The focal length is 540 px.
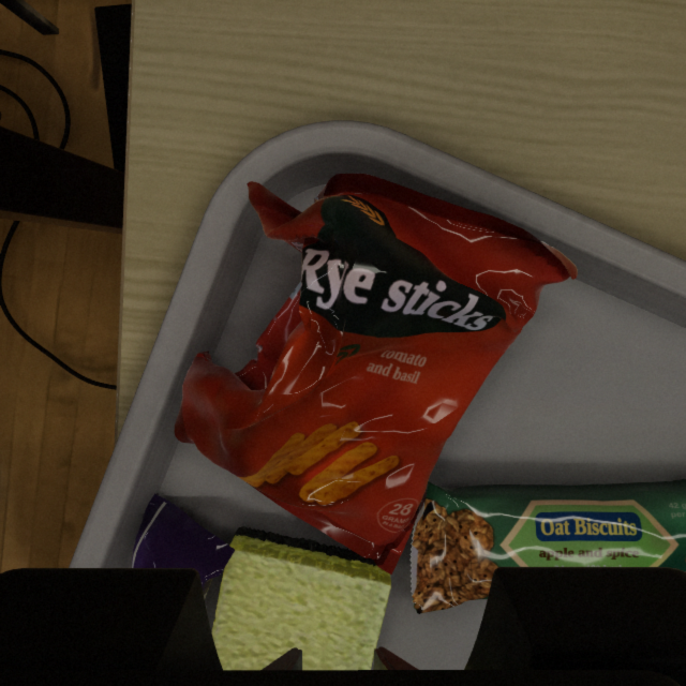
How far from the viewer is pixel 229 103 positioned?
22.0cm

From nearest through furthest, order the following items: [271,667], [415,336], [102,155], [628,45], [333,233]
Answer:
[271,667] → [333,233] → [415,336] → [628,45] → [102,155]

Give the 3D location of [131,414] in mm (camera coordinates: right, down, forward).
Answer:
(-86, 29, 219)

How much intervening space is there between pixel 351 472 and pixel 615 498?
0.110 m

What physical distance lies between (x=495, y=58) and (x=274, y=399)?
165 mm

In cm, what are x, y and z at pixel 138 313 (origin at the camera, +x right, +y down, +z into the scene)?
(-8.9, -1.3, 23.4)

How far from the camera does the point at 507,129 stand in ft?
0.710

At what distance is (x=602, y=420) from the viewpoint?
227 mm

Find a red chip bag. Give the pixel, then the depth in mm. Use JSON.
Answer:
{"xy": [432, 337], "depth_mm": 173}

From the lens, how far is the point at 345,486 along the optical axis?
0.636 feet

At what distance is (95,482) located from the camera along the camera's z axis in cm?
102.0

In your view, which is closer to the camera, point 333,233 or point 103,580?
point 103,580

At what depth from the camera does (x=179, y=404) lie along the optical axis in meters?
0.226

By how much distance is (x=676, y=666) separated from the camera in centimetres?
4.2

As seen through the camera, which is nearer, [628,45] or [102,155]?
[628,45]

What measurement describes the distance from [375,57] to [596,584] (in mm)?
215

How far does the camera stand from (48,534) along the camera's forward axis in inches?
40.99

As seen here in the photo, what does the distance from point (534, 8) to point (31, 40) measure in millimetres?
998
